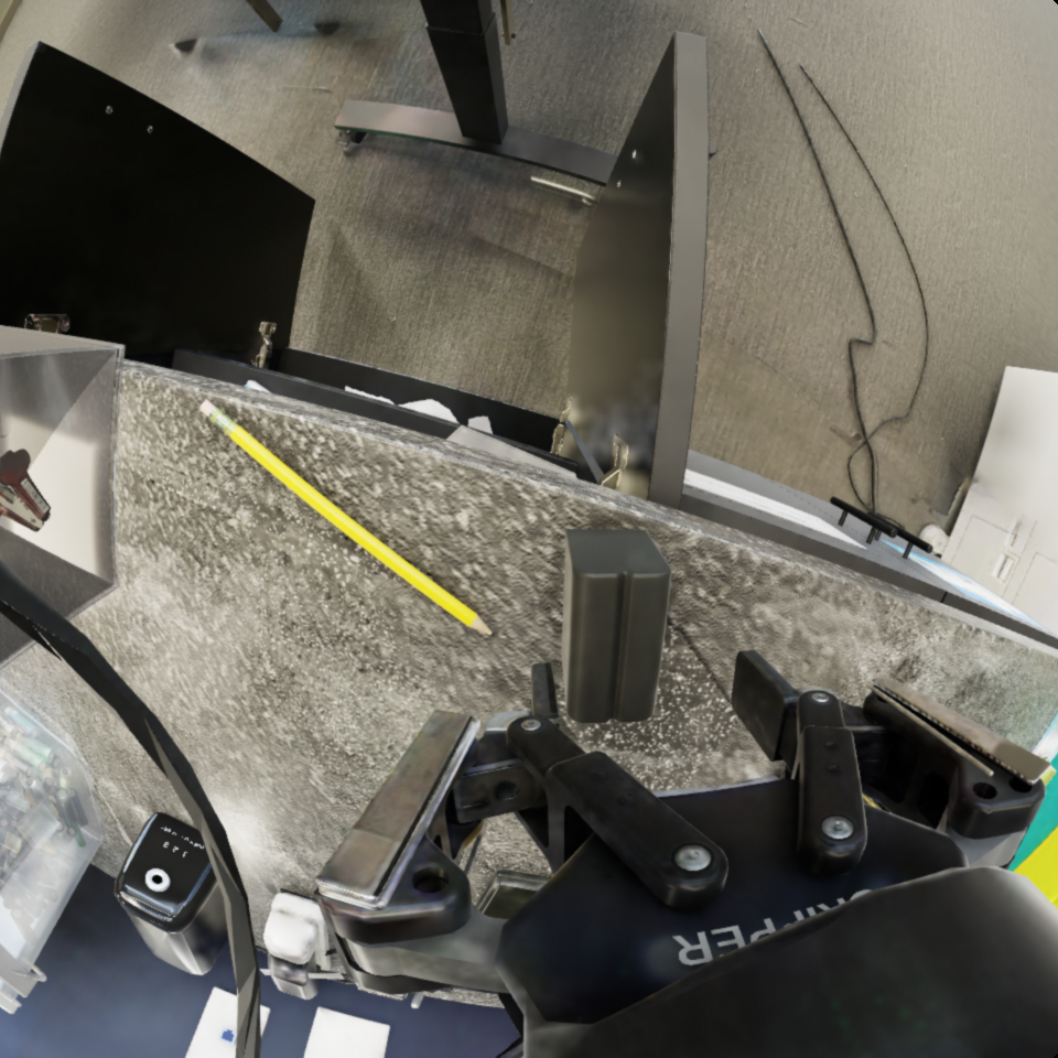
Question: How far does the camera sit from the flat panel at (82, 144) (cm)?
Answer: about 27.5 centimetres

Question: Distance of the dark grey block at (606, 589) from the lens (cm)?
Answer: about 18.8 centimetres

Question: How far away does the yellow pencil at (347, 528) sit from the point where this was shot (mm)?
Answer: about 235 millimetres

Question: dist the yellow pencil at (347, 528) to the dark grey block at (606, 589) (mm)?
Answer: about 125 millimetres

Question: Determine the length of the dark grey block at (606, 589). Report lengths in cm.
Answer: about 8.4 centimetres

